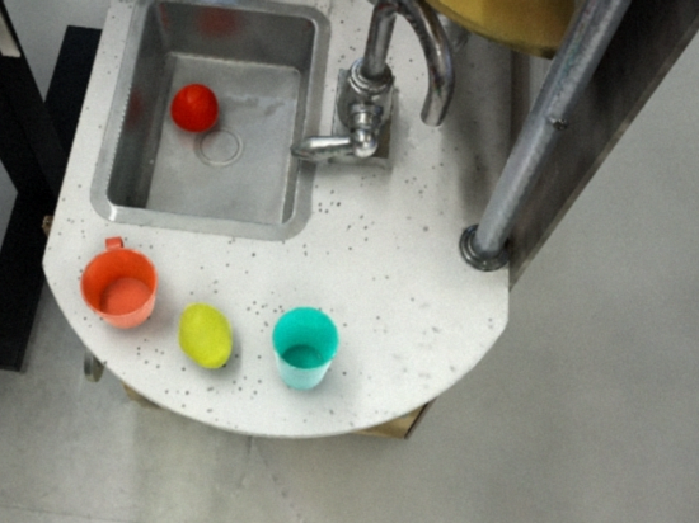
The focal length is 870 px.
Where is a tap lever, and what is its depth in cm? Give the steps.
Location: (366, 125)
Endpoints: (301, 138), (378, 134)
Size in pixels = √((378 − 301)² + (138 − 134)²) = 77 px
Real size ≈ 6.5 cm
Depth = focal length × real size ÷ size in pixels = 870 × 6.5 ÷ 77 = 73.4 cm
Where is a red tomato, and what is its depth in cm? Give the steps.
Location: (195, 103)
Endpoints: (170, 108), (218, 108)
Size in pixels = 218 − 170 = 48 px
Real size ≈ 4.5 cm
Depth = focal length × real size ÷ size in pixels = 870 × 4.5 ÷ 48 = 81.6 cm
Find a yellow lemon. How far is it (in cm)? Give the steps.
Location: (206, 320)
Endpoints: (205, 303), (205, 366)
Size in pixels = 366 − 303 = 63 px
Real size ≈ 4.8 cm
Depth = focal length × real size ÷ size in pixels = 870 × 4.8 ÷ 63 = 66.3 cm
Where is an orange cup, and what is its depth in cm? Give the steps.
Location: (130, 273)
Endpoints: (90, 261), (152, 308)
Size in pixels = √((152 − 90)² + (308 − 261)²) = 78 px
Real size ≈ 6.0 cm
Depth = focal length × real size ÷ size in pixels = 870 × 6.0 ÷ 78 = 66.9 cm
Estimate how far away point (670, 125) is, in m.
1.497
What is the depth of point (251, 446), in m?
1.229
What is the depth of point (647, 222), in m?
1.414
